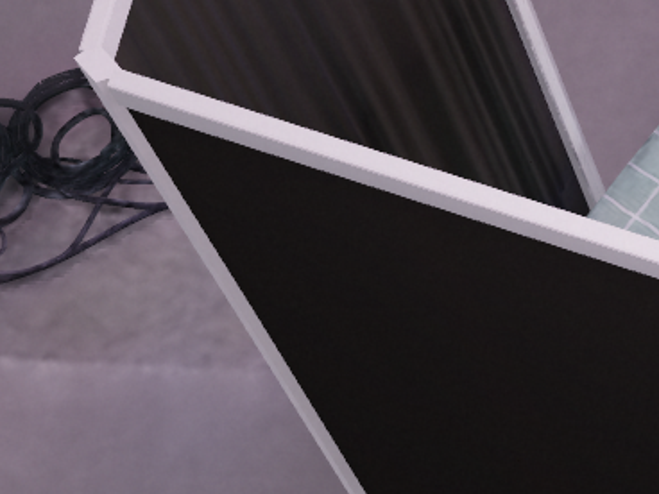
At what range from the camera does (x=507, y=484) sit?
3.08 metres

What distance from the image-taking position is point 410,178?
8.367 ft

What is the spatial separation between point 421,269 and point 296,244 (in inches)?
4.06

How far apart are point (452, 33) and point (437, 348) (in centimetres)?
57.1

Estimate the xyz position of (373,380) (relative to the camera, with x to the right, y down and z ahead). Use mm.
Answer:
(31, 93, 2983)

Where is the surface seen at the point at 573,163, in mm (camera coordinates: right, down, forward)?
(217, -74, 3776)

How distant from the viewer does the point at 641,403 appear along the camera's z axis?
277.1 centimetres

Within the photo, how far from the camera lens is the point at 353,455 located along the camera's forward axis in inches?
125.19

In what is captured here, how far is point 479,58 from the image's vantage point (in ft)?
11.31

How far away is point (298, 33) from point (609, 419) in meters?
0.38

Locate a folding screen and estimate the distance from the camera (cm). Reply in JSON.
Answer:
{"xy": [550, 405], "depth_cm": 286.2}

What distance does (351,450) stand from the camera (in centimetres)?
316.9

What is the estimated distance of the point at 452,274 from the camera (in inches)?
105.94

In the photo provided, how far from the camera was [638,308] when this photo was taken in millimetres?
2597
